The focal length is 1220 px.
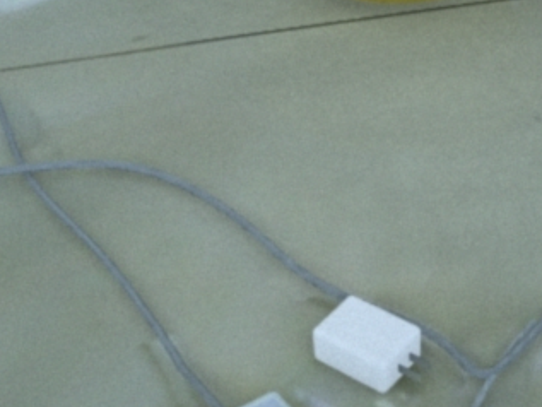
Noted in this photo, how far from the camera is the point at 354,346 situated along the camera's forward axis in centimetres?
73.5

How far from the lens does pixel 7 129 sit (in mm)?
979

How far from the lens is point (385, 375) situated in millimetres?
727

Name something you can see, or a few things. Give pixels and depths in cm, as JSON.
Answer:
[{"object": "white charger", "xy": [377, 341], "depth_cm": 73.7}]

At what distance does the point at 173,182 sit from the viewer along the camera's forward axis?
2.995ft

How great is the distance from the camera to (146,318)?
2.623ft

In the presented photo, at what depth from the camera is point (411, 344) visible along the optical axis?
2.427ft
